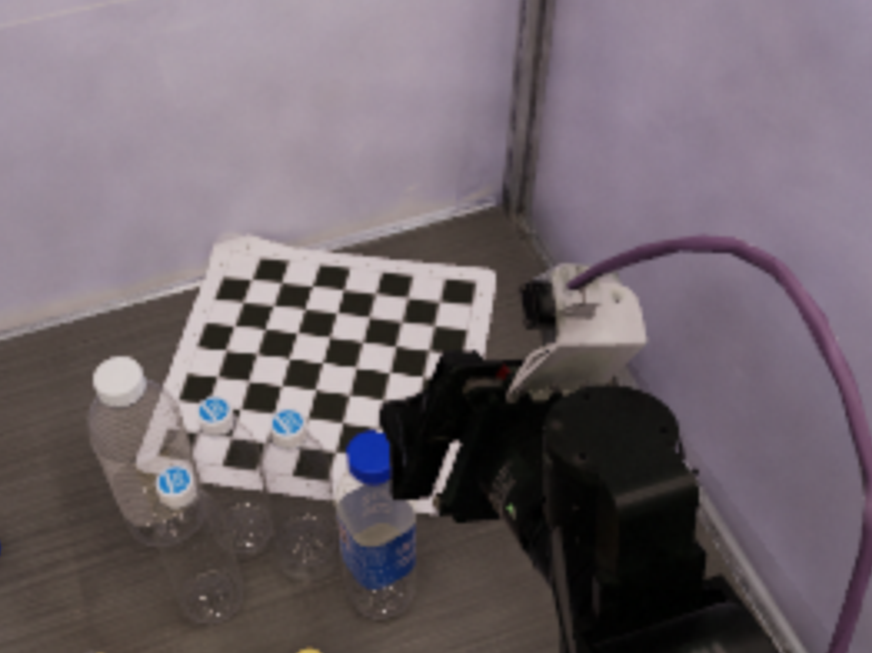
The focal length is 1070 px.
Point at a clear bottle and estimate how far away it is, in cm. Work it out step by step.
Position in the image: (384, 548)
Edges: (340, 543), (415, 543)
Span in the image = 415 - 340 = 75 px
Actual span ≈ 6.3 cm
Distance from the camera = focal length × actual span / span in the image = 1070 × 6.3 / 75 = 89.9 cm
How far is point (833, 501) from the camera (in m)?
0.884
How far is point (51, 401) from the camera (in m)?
1.173
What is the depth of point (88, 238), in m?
1.212
